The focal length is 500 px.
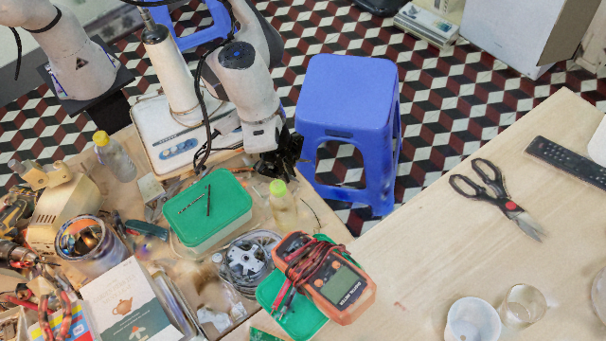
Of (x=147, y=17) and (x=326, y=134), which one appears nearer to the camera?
(x=147, y=17)

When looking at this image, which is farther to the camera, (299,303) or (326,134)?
(326,134)

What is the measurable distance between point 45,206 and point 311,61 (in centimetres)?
87.7

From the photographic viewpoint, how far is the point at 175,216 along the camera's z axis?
1060mm

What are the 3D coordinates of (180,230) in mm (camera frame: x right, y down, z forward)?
(-254, 125, 1041)

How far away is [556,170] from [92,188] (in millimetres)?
981

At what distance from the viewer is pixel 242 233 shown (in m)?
1.060

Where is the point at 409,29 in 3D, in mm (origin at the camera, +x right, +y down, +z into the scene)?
(463, -611, 2182)

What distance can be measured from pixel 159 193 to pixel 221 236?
0.617ft

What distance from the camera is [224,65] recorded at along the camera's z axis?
0.882 metres

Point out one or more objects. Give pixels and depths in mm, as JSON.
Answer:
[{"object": "cream motor housing", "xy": [78, 198], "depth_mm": 1061}, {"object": "red handled pliers", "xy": [45, 331], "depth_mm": 817}, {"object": "blue stool", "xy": [351, 97], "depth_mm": 1472}, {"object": "orange digital multimeter", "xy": [352, 284], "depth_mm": 808}, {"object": "black remote control", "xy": [536, 150], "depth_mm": 1036}]

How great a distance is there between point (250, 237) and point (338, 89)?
24.30 inches

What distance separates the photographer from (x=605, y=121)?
95.5cm

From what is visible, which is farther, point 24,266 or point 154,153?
point 154,153

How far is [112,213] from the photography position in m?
1.133

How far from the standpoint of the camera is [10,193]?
3.727 ft

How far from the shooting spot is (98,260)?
0.972 metres

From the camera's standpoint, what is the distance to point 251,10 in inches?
38.08
